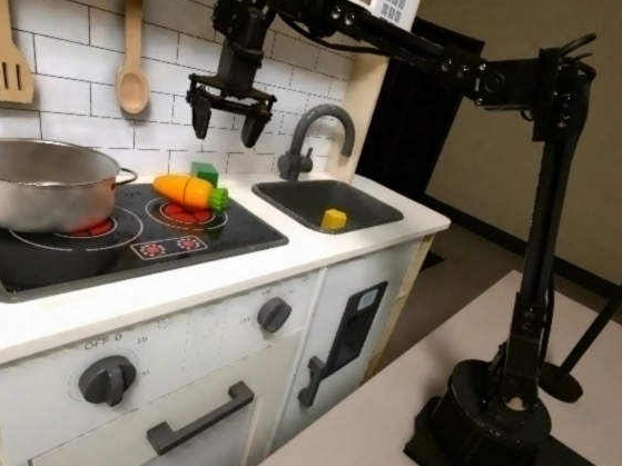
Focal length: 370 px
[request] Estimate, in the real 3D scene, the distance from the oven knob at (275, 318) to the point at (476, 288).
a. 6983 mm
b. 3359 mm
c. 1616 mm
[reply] c.
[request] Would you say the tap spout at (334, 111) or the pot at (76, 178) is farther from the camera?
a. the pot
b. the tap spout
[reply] b.
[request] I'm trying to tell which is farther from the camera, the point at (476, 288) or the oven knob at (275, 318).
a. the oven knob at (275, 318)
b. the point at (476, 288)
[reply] b.
